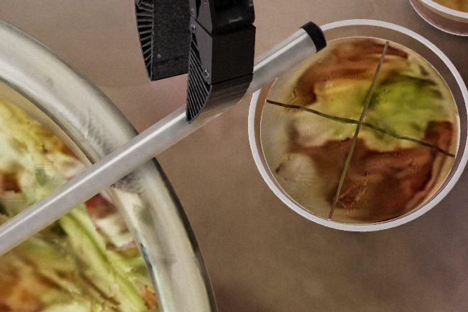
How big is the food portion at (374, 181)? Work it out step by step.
Actual size ≈ 5.5 cm
Endpoints: (345, 172), (427, 199)
Apparent size = √((427 − 345)² + (199 − 172)²) = 86 px
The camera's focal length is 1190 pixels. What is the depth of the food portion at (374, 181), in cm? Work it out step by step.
Distance from the camera = focal length × actual size ÷ apparent size = 1190 × 5.5 ÷ 86 = 76.1 cm
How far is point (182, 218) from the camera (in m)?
0.696
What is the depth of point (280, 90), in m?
0.799
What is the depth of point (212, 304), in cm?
68.2
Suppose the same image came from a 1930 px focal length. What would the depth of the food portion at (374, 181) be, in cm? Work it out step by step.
Distance from the camera = focal length × actual size ÷ apparent size = 1930 × 5.5 ÷ 86 = 123.4 cm
